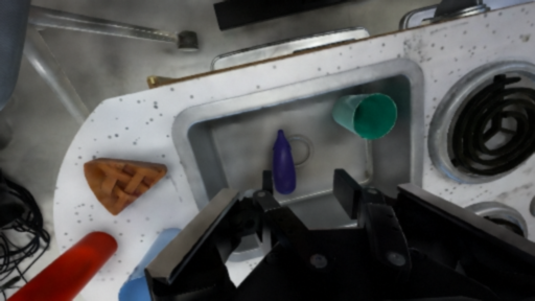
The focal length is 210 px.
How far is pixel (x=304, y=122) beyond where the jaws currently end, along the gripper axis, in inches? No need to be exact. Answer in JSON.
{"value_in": 5}

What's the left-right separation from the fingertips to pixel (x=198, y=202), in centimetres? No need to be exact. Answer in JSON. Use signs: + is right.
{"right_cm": -10}

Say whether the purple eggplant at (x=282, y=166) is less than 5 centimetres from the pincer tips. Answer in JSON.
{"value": false}

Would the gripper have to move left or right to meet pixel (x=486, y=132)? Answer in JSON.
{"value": "right"}

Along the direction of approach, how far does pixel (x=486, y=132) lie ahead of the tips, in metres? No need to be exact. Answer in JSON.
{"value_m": 0.06}

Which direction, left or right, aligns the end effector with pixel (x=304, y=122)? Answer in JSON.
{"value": "right"}

